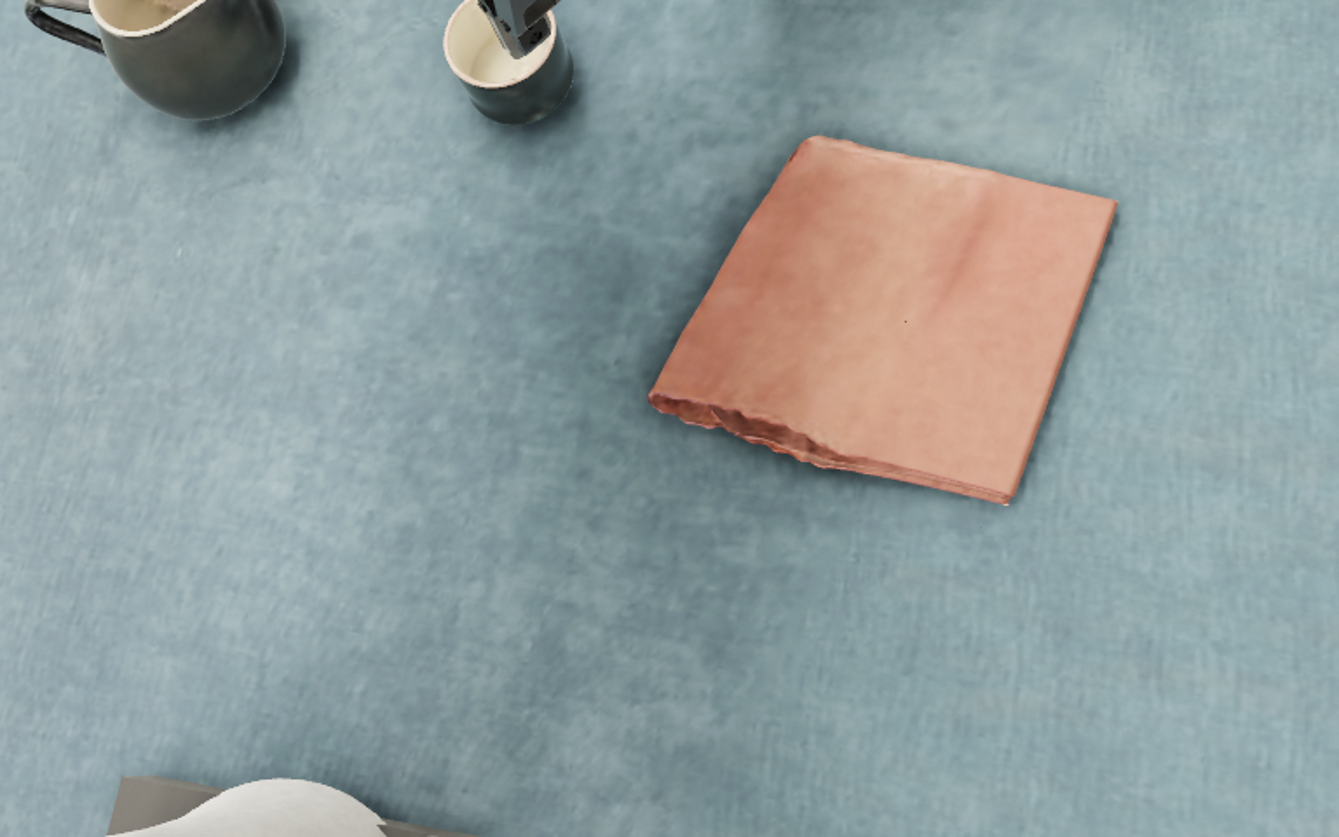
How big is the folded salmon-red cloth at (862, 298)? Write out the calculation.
True span ~ 15.9 cm
Edge pixels: (729, 254), (1061, 365)
Apparent span = sqrt((1061 - 729)**2 + (365 - 254)**2) = 350 px
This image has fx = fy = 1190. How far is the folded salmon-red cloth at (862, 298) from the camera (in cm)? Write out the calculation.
Distance from the camera = focal length * true span / apparent span = 1190 * 15.9 / 350 = 54.1 cm
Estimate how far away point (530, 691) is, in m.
0.536
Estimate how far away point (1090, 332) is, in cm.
53.9
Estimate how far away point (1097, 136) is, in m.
0.563
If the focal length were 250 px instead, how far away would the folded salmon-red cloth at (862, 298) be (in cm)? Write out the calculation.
Distance from the camera = focal length * true span / apparent span = 250 * 15.9 / 350 = 11.4 cm
